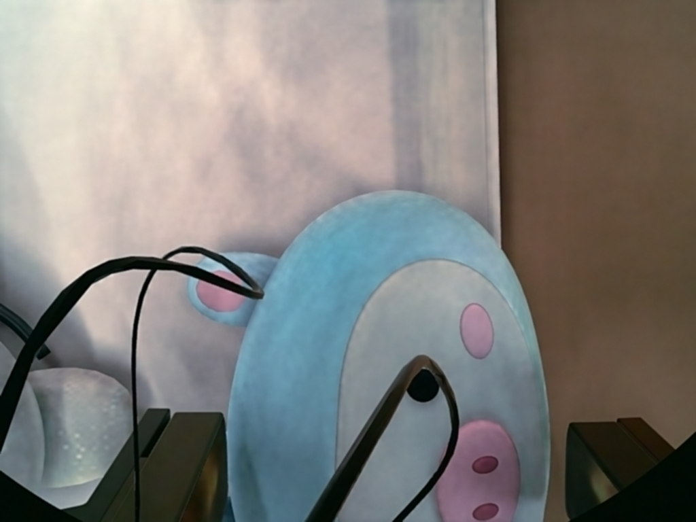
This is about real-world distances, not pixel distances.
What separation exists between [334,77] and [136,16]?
0.171 ft

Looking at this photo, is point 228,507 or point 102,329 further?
point 102,329

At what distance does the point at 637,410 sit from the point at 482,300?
0.305 ft

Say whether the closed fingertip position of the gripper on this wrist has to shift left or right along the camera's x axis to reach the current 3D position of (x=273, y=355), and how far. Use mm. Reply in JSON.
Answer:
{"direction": "left", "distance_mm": 25}

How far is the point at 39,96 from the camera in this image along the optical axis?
202 millimetres

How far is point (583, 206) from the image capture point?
212mm

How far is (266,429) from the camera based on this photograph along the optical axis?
160 millimetres

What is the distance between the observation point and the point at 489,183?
7.59 inches

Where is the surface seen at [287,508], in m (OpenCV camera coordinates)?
(-0.012, 0.049, 0.156)

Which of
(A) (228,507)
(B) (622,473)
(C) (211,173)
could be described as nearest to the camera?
(B) (622,473)

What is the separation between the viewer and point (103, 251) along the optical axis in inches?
8.22

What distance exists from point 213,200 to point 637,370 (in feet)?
0.412

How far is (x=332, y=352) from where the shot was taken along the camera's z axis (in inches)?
5.99

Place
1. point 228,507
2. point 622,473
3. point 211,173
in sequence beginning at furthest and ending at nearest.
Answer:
point 211,173, point 228,507, point 622,473

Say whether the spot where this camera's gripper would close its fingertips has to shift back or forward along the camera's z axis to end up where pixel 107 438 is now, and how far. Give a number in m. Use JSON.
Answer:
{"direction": "forward", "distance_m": 0.023}

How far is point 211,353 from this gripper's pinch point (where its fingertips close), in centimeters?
6.5

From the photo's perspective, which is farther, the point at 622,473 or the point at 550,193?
the point at 550,193

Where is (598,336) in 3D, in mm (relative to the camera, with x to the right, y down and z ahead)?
(69, 21, 218)

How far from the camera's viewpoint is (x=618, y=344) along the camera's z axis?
0.715 feet

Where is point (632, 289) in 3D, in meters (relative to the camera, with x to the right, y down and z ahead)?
(0.078, 0.008, 0.216)

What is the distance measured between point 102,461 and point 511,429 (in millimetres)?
103

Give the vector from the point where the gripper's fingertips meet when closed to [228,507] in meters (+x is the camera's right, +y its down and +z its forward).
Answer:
(-0.037, 0.019, 0.013)

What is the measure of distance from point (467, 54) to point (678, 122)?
0.202 feet

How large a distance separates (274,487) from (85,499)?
3.48 inches

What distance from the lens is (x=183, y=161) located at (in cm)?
20.5

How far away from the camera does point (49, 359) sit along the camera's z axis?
0.700ft
